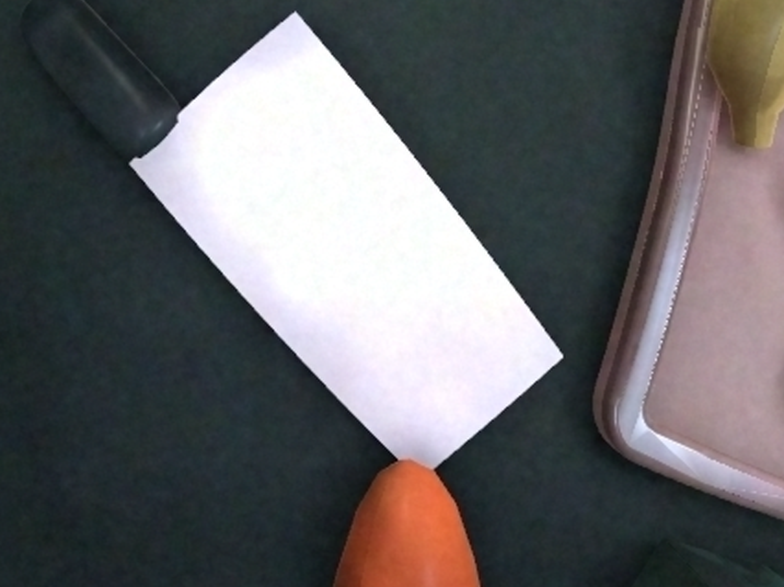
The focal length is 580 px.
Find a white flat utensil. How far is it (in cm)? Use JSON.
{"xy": [317, 256], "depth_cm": 12.9}
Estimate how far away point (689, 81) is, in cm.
12.3
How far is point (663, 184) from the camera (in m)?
0.13
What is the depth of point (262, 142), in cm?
12.5
